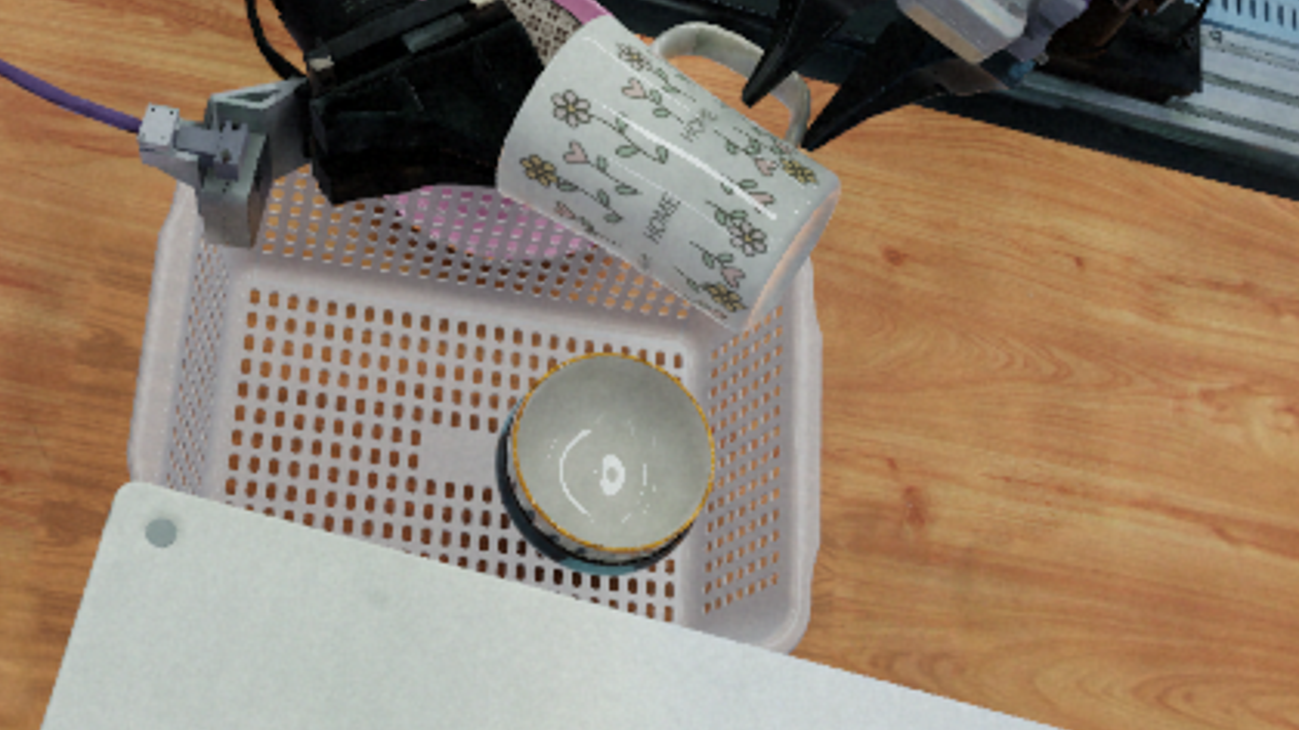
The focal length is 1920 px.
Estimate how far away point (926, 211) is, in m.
1.235
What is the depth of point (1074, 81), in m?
1.308
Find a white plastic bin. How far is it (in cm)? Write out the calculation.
Location: (459, 459)
Endpoints: (145, 314), (819, 461)
Size in the image = √((819 - 145)² + (461 - 314)²) = 690 px
Actual size ≈ 35.6 cm
Distance = focal length × actual size / size in the image = 1920 × 35.6 / 690 = 99.1 cm
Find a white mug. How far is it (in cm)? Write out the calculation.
Location: (703, 224)
Endpoints: (544, 70), (822, 234)
Size in the image = √((822 - 544)² + (234 - 70)²) = 323 px
Actual size ≈ 13.7 cm
Distance = focal length × actual size / size in the image = 1920 × 13.7 / 323 = 81.4 cm
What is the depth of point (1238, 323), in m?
1.275
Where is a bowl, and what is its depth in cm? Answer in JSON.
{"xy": [567, 555], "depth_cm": 101.5}
